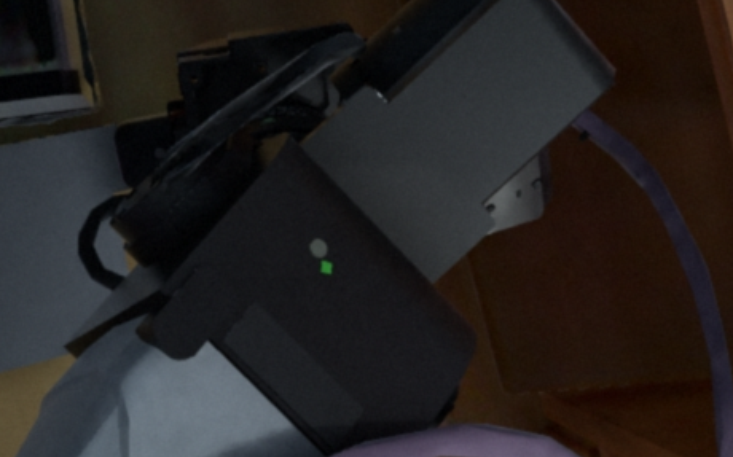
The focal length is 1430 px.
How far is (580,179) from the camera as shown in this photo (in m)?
0.60

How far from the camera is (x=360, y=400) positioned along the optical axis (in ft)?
1.02

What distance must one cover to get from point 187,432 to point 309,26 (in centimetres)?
22.2

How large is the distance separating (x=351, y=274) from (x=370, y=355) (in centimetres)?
1.9

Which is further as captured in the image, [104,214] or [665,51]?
[665,51]

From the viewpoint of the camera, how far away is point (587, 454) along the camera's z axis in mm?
604

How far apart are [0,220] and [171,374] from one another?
0.986 feet

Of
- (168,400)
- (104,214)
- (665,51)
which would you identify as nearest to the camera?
(168,400)

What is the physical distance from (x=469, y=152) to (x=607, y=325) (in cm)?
26.0

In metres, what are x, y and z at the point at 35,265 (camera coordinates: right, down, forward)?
(-0.133, 0.015, 0.575)

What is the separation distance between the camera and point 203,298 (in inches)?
11.65

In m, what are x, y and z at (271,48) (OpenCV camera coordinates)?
(-0.032, -0.060, 0.481)

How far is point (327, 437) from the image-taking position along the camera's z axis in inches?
11.93

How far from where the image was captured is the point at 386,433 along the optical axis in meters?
0.31

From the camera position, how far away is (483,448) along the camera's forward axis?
0.32 m

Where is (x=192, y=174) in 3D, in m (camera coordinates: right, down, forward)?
(-0.039, -0.012, 0.319)

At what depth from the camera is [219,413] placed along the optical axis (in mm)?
292

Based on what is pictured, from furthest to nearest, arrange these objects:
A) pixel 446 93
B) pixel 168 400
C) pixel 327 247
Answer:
pixel 446 93 > pixel 327 247 > pixel 168 400

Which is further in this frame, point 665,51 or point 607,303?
point 607,303

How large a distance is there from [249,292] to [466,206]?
8.6 centimetres

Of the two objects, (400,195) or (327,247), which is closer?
(327,247)

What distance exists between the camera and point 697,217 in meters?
0.57

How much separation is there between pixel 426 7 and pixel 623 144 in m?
0.10
